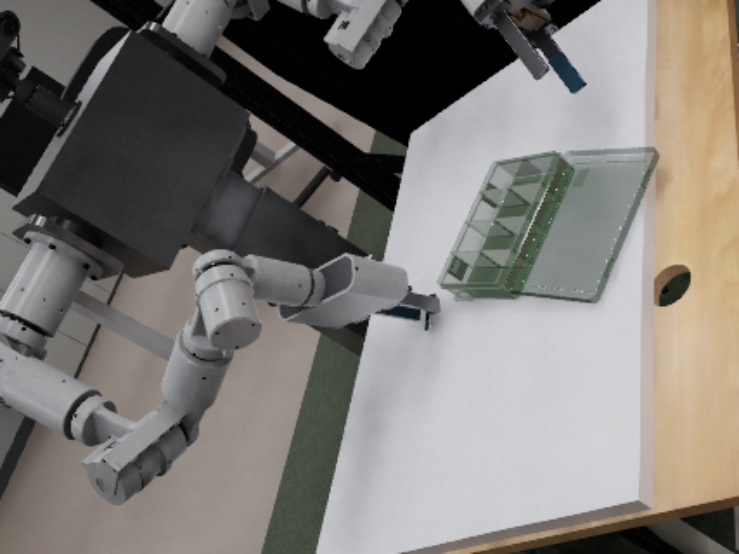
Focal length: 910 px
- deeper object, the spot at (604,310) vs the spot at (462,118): The spot at (462,118)
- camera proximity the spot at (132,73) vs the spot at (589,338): The spot at (589,338)
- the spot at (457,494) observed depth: 102.0 centimetres
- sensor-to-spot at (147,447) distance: 111.8 centimetres
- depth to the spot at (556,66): 113.0 centimetres
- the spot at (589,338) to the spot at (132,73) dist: 83.4 centimetres
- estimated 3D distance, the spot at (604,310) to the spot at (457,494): 26.0 centimetres
